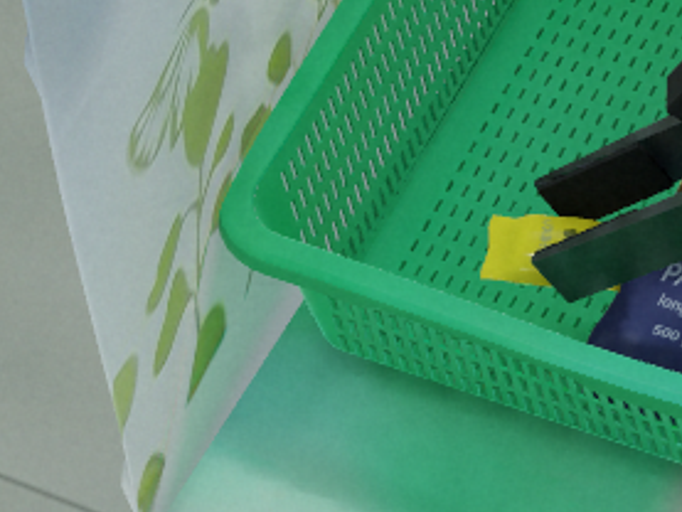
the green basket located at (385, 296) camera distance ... 7.2 ft
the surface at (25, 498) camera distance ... 10.5 ft
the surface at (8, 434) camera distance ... 10.6 ft
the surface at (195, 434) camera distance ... 7.5 ft
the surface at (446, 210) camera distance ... 7.7 ft
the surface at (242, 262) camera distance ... 7.3 ft
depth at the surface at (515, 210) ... 7.7 ft
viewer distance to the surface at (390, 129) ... 7.7 ft
